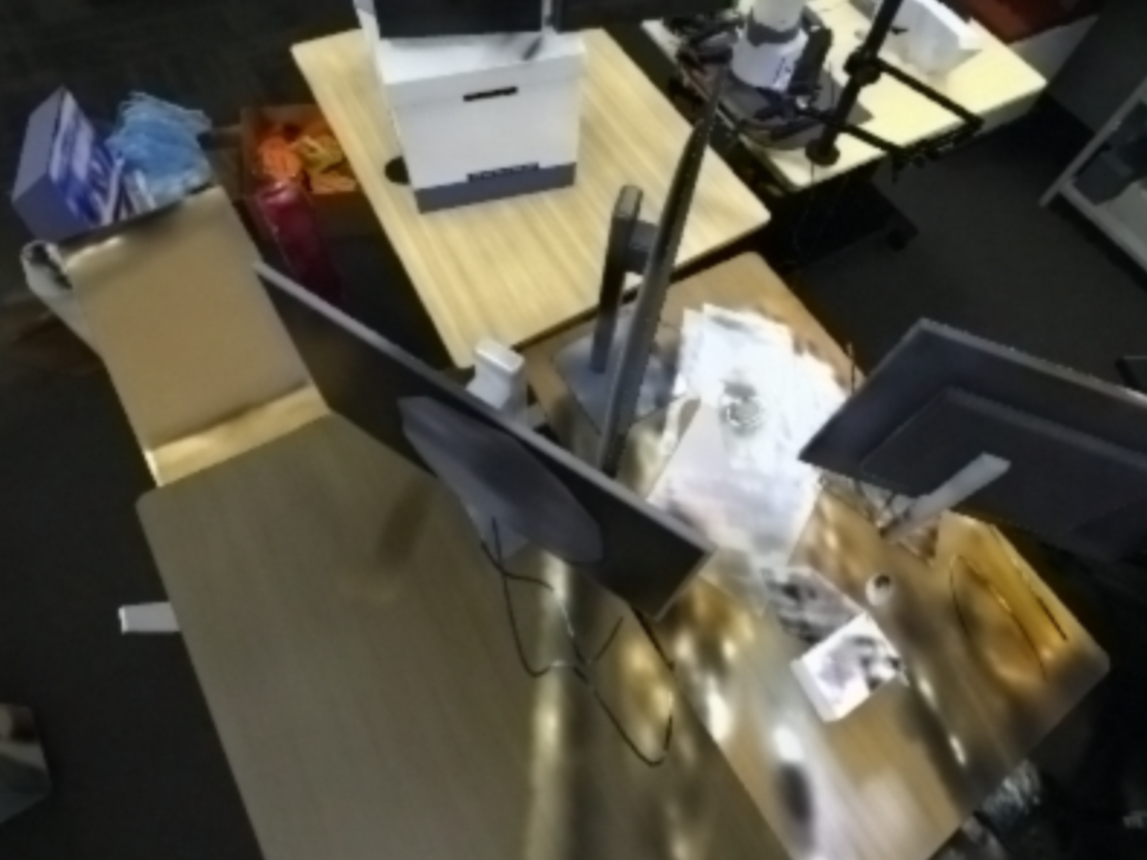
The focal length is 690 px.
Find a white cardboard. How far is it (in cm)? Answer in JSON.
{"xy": [427, 65], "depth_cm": 113.2}
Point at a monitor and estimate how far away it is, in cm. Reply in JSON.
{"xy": [621, 386], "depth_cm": 76.1}
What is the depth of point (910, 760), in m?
1.051
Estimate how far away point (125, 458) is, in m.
1.862
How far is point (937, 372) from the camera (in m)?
0.861
